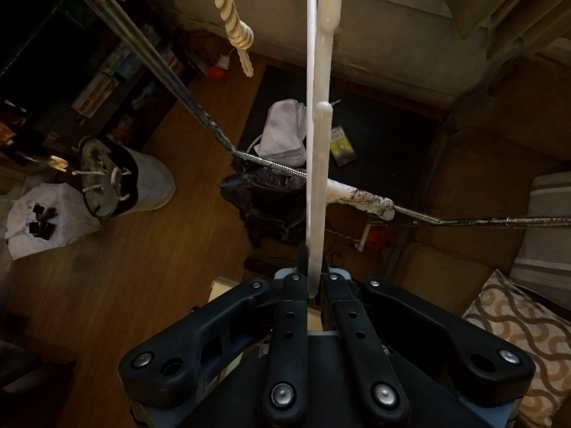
Input: Estimate depth: the cream knotted rope at column 238, row 40. Answer in millimetres.
Output: 190
Input: dist the white plastic hanger at column 319, row 100 to the spot at column 201, row 59 (millimetres)?
Output: 1824
Input: When you look at this photo, can you tell me which of the two, the white plastic hanger at column 319, row 100 or the patterned cloth at column 380, row 204, is positioned farther away from the camera that took it?
Output: patterned cloth
Input: Does the laundry basket at column 122, row 189 or the spot at column 177, row 332 sit farther from the camera?
Output: laundry basket at column 122, row 189
Input: What's the range from the camera to the spot at column 410, row 87 (millimetres)?
Output: 1442
Input: Check the photo: how much farther is the spot at column 201, row 59 than the spot at column 15, row 122 (millimetres)?
Output: 449
Input: The spot at column 368, row 58: less than 3100 mm from camera?
Output: Yes.
